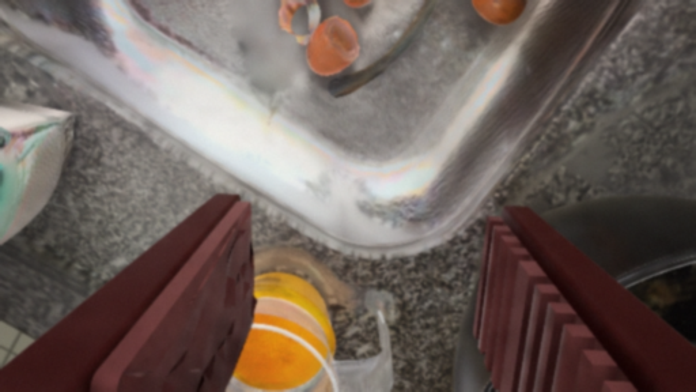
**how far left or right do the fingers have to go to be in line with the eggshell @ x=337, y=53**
Maybe 2.5 cm left.

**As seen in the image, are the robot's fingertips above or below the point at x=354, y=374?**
In the image, the robot's fingertips are above the point at x=354, y=374.

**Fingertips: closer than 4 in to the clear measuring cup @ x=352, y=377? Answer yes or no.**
no

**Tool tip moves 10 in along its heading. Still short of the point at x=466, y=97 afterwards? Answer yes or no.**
yes

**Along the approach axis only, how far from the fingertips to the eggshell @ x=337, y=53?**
Still 36.4 cm.

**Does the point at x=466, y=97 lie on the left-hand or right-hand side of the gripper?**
Should be right.

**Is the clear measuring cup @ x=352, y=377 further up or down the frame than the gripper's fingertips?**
In the frame, the clear measuring cup @ x=352, y=377 appears further down.

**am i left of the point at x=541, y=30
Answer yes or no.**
yes

